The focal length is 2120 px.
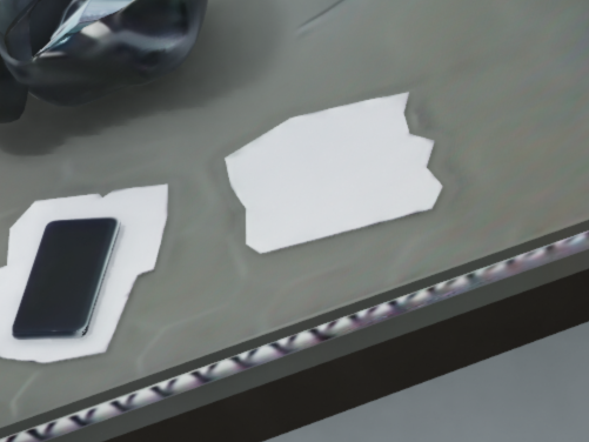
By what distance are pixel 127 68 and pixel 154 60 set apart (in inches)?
1.20

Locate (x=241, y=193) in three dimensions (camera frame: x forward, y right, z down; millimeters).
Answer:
(2192, -55, -29)

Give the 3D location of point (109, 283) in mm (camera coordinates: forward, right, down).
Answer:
(2121, -185, 63)

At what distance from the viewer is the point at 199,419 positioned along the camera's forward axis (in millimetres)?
2510

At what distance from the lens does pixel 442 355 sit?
257.6cm

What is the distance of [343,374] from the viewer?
254.2cm

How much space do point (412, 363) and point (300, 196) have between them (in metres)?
0.46

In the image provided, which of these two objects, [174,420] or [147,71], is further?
[174,420]

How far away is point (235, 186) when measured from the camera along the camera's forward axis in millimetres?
2202

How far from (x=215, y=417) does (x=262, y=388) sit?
0.217ft

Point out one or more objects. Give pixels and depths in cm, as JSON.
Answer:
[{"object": "dark curved shell", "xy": [18, 4], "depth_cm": 236.6}, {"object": "black phone", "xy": [71, 256], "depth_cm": 214.8}, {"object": "white paper sheet", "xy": [390, 176], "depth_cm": 216.9}]

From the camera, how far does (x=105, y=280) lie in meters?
2.13

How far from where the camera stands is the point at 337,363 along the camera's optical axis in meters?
2.53

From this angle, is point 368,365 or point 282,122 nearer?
point 282,122

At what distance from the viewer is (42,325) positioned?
2.08m

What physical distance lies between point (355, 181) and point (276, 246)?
117 millimetres

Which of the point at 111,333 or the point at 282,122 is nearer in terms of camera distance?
the point at 111,333

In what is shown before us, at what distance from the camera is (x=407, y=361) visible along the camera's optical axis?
2.56 metres
